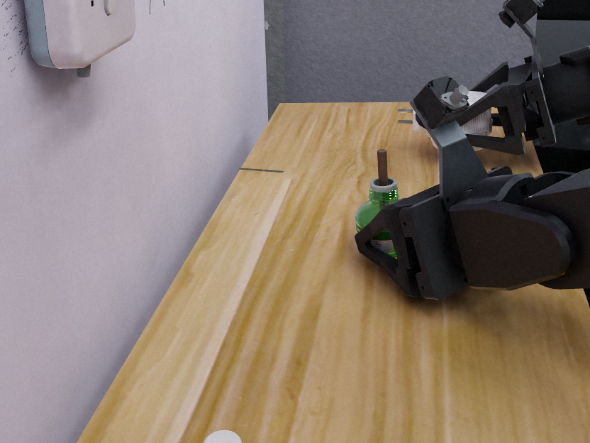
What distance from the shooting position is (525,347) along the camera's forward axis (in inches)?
18.49

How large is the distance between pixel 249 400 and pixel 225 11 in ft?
1.789

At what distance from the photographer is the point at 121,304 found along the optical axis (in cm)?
54.6

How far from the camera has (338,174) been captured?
0.740 m

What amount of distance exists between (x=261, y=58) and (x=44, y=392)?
0.764 m

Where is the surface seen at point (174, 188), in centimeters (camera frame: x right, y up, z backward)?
(-10.9, 3.0, -67.3)

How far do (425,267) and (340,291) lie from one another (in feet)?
0.255

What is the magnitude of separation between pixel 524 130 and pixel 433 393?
13.28 inches

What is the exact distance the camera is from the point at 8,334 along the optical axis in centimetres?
38.1

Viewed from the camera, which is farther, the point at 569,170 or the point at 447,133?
the point at 569,170

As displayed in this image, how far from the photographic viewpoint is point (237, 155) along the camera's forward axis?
954 mm

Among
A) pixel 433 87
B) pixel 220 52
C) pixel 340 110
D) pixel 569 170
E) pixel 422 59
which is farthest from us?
pixel 569 170

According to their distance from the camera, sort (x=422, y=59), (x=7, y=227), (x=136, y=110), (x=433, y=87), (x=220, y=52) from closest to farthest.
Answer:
(x=7, y=227) < (x=433, y=87) < (x=136, y=110) < (x=220, y=52) < (x=422, y=59)

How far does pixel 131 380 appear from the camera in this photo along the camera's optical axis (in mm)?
462

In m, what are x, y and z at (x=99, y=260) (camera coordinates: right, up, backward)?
(-0.132, -0.026, -0.500)

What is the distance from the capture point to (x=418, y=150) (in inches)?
30.99

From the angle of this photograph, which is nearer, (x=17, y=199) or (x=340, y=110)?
(x=17, y=199)

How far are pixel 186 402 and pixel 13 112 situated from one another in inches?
7.53

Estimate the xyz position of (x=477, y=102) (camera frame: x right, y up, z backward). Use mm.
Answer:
(171, 112, -700)

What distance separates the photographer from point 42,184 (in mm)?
414

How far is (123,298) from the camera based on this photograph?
55.0cm

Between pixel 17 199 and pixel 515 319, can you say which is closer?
pixel 17 199

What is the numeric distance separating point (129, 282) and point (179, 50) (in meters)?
0.230
